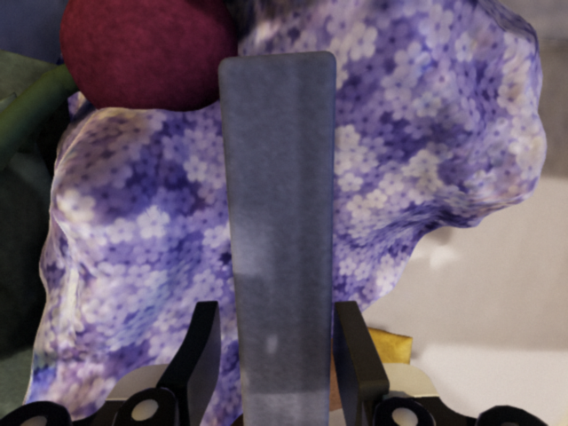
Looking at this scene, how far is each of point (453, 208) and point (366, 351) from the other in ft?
0.23

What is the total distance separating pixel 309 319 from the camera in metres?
0.10

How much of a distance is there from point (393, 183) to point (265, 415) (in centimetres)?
9.4

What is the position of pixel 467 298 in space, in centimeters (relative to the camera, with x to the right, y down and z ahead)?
(12.3, 5.8, 21.8)

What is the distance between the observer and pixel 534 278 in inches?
8.27

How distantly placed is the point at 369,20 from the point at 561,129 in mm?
164

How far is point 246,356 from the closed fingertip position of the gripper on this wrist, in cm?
1.5

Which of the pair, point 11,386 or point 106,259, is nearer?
point 106,259

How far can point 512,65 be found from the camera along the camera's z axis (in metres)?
0.10

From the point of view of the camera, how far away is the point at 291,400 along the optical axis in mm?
107

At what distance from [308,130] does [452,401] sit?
10.17 inches

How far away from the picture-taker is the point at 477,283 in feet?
0.70

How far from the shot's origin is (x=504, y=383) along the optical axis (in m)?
0.23

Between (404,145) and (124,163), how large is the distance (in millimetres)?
87

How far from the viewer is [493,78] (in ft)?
0.33

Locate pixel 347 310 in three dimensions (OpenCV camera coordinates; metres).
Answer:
(0.020, 0.031, 0.103)

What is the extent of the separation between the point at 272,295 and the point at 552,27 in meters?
0.18

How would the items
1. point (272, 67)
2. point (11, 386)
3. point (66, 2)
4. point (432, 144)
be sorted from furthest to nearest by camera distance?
point (66, 2), point (11, 386), point (432, 144), point (272, 67)

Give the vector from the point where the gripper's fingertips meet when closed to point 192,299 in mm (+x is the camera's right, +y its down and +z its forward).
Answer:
(-33, -6, 11)

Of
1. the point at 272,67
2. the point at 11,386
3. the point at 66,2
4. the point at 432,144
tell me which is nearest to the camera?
the point at 272,67

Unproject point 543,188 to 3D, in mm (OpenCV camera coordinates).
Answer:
(155, -15, 194)

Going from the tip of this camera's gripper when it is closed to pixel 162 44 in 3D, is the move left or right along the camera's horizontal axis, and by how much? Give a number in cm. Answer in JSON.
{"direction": "left", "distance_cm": 3.4}

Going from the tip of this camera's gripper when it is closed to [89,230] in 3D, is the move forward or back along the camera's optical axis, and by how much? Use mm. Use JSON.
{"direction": "back", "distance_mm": 23}

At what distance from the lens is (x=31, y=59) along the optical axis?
4.35 inches

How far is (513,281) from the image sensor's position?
21.2 centimetres

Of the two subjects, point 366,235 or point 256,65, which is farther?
point 366,235

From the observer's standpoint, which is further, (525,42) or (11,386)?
(11,386)
